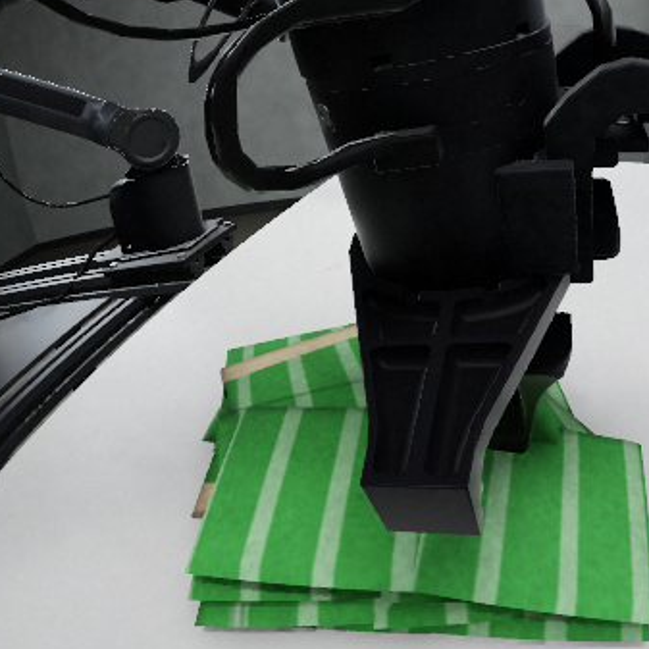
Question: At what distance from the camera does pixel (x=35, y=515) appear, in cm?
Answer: 26

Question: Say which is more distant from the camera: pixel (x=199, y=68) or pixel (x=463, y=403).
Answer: pixel (x=199, y=68)

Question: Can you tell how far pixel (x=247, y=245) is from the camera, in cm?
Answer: 62

